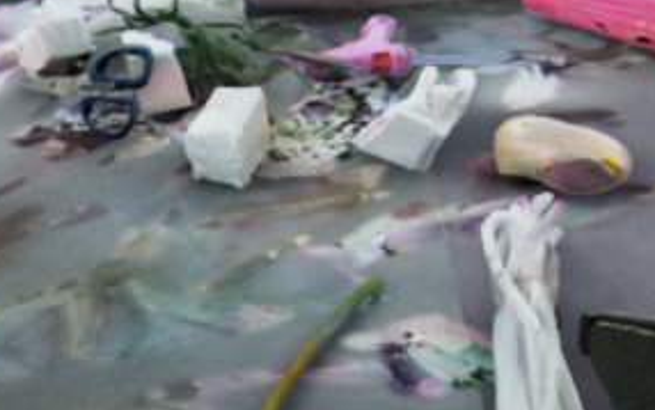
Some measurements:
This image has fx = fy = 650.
The distance from the blue scissors located at [79, 90] to the white block located at [67, 35] is 6.6 cm.
Checking the blue scissors located at [79, 90] against the point at [406, 127], the one with less depth is the point at [406, 127].
Between the white plastic holder located at [401, 140] and the white block located at [67, 35], the one that lies farther from the camera is the white block.
The point at [543, 269] is at a depth of 33.2 cm.
The distance between the lens and the point at [424, 143] is 43.5 cm.
The z-distance from the camera to the point at [546, 58] is 57.4 cm.
The distance of the white plastic holder located at [401, 140] from the point at [546, 58] is about 20.9 cm.
The z-distance from the camera to the point at [557, 237] is 37.6 cm.
